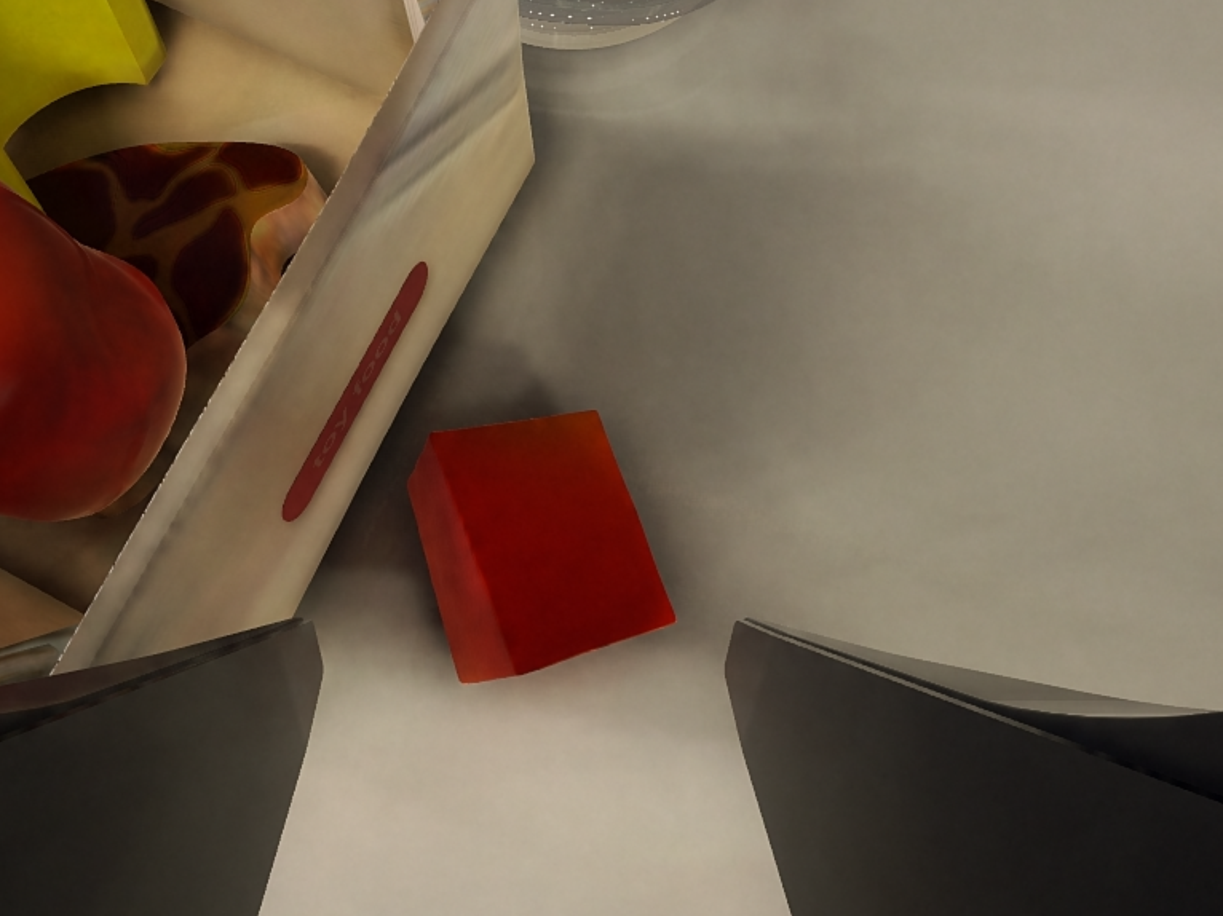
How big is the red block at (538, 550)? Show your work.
Real size ~ 4.0 cm
Edges: (502, 423), (570, 659)
Size in pixels = sqrt((570 - 502)**2 + (659 - 423)**2) = 246 px
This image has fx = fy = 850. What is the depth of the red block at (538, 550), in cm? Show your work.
Depth = focal length * real size / size in pixels = 850 * 4.0 / 246 = 13.8 cm
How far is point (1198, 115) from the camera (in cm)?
17.7
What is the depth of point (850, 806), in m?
0.083
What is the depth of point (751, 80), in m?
0.185
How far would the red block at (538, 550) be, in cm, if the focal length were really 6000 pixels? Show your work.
Depth = focal length * real size / size in pixels = 6000 * 4.0 / 246 = 97.6 cm
